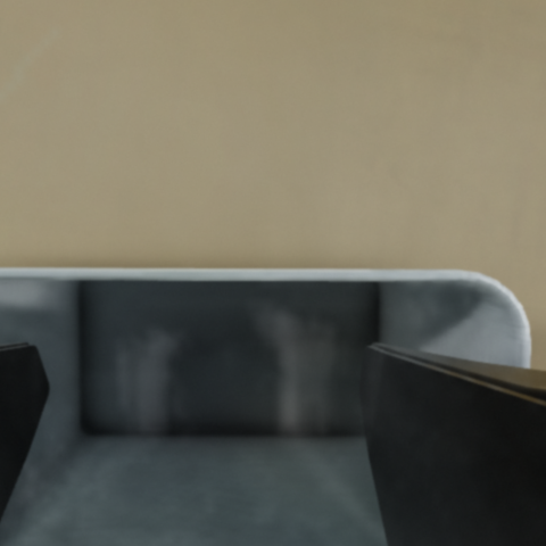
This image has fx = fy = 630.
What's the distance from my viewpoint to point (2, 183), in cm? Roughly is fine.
18 cm.
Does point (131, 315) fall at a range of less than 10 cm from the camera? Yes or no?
No.
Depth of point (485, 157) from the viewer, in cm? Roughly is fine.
18 cm.
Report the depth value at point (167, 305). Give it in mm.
173 mm.
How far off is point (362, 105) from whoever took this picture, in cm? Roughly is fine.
18 cm.
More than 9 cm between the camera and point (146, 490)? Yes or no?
Yes.
